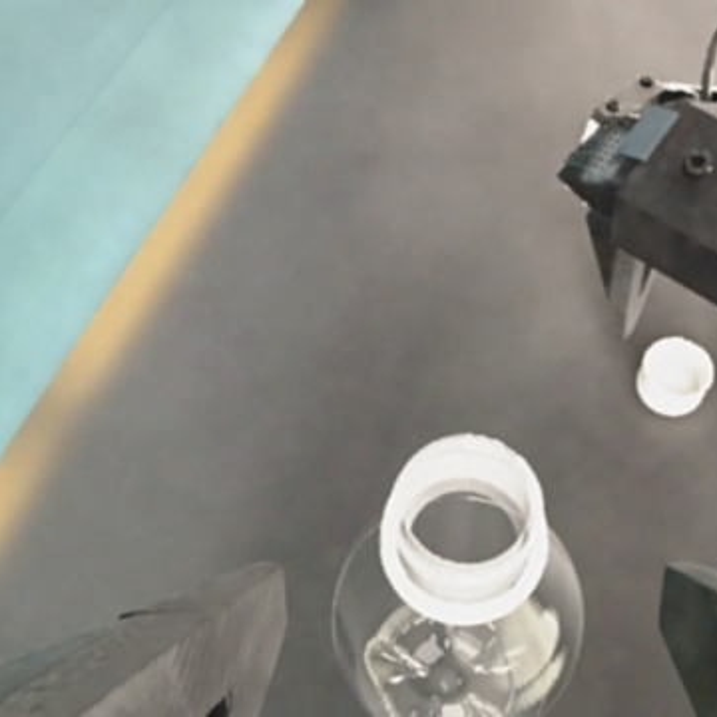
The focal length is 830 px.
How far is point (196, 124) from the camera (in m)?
0.437
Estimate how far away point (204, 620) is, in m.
0.096
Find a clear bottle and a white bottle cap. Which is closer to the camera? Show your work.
Clear bottle: pixel (465, 630), depth ≈ 16.0 cm
White bottle cap: pixel (666, 369), depth ≈ 38.4 cm
Depths: 16.0 < 38.4
Closer: clear bottle
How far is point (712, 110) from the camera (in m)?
0.215
